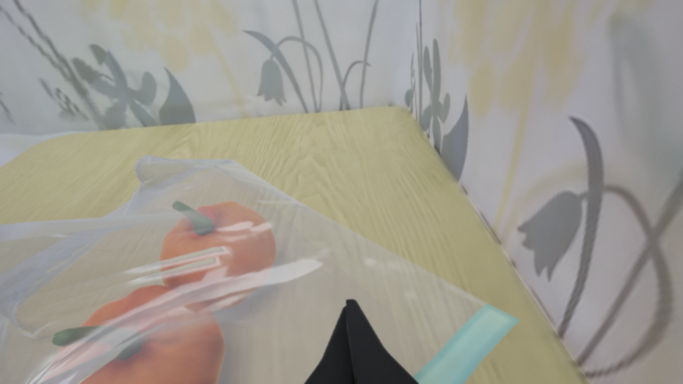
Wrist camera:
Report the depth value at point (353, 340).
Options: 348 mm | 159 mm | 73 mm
73 mm
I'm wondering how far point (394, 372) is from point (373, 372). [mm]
4 mm
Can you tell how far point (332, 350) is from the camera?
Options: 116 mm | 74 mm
74 mm
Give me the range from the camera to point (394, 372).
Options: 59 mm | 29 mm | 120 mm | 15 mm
59 mm
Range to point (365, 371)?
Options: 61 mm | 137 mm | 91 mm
61 mm
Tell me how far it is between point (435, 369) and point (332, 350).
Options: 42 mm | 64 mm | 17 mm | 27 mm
42 mm
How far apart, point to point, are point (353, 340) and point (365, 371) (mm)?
13 mm
